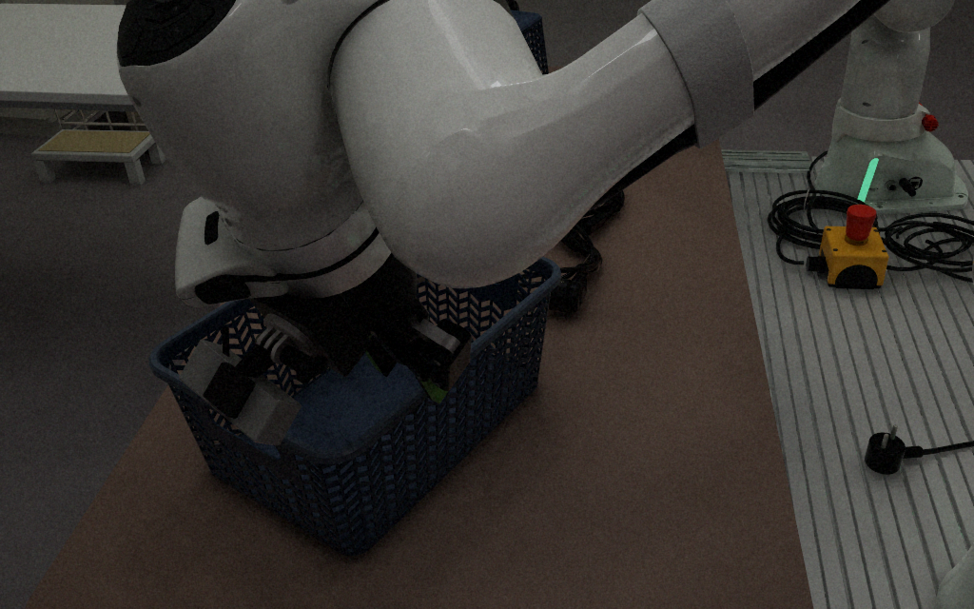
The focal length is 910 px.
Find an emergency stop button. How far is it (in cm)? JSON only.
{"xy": [858, 245], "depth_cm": 121.9}
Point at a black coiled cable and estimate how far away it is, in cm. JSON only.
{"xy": [561, 302], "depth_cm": 96.4}
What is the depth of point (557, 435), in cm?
82.6
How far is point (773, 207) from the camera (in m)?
1.355
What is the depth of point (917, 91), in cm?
132.8
